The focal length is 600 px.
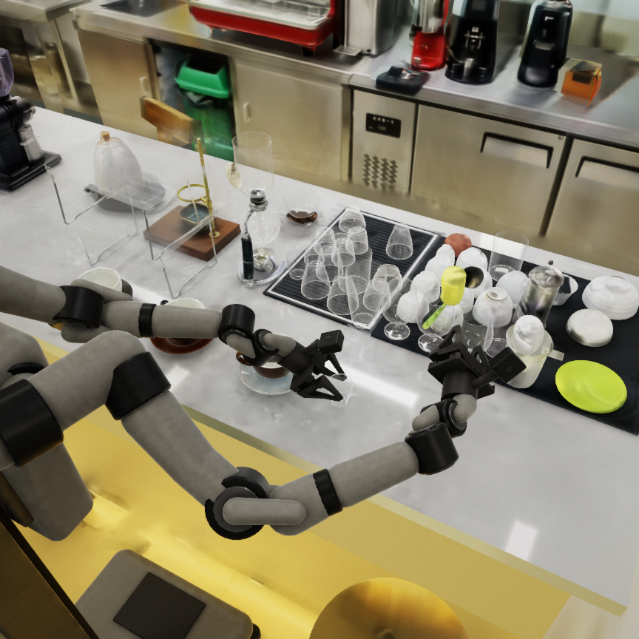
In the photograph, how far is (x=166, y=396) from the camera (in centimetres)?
82.8

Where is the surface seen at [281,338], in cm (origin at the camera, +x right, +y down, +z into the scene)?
(-7.1, 3.5, 112.0)

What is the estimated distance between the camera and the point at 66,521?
100.6cm

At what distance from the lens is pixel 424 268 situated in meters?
1.57

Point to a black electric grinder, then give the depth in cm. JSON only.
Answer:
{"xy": [3, 129], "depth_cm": 181.5}

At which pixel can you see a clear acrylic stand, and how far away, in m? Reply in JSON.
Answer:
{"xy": [117, 174], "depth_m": 1.411}

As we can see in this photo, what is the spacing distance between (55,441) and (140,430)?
102mm

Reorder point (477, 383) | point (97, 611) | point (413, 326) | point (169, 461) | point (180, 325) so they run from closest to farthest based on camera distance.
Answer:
point (169, 461)
point (477, 383)
point (180, 325)
point (413, 326)
point (97, 611)

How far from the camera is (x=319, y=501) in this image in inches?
32.14

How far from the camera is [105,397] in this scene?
31.63 inches

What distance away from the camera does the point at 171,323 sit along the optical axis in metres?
1.09

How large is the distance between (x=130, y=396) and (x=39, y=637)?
0.62 meters

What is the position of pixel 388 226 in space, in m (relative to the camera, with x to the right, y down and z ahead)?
(0.198, -0.265, 1.713)

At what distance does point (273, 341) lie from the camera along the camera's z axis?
43.35 inches

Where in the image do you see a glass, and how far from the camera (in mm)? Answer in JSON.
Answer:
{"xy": [321, 282], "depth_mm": 1460}

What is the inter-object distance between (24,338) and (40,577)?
1.607 ft

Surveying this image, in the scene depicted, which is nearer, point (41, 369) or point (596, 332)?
point (41, 369)

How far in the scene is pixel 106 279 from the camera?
58.93 inches

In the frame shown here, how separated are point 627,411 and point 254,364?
0.77 metres

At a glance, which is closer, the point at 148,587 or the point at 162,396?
the point at 162,396
